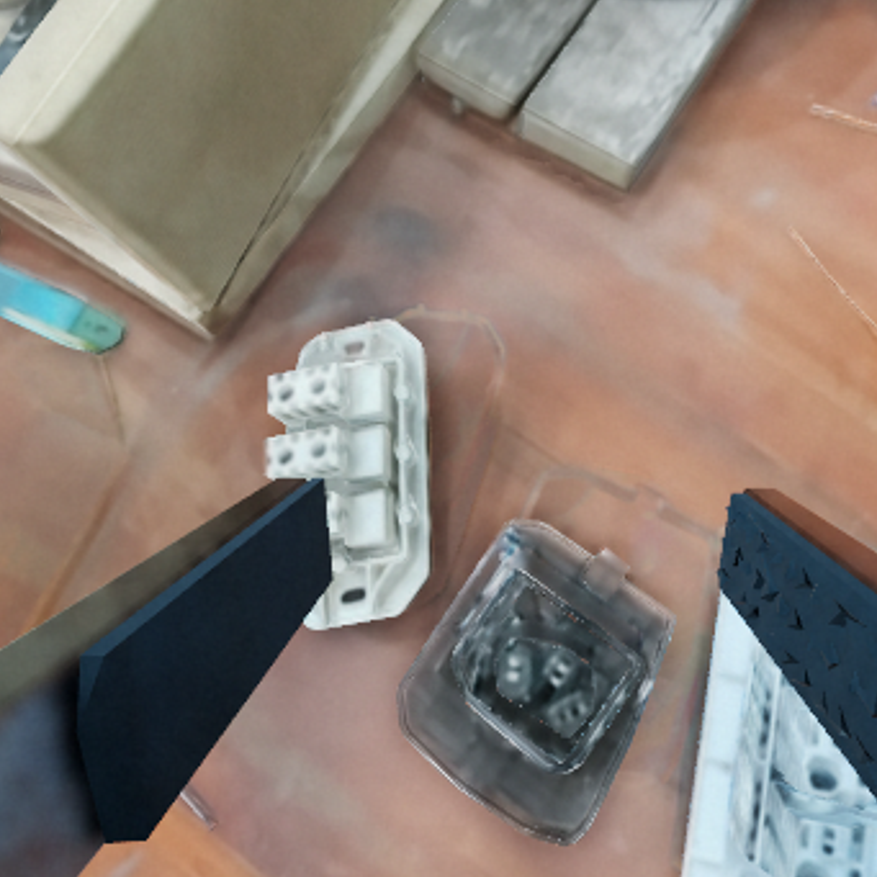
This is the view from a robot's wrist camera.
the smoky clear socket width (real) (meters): 0.071
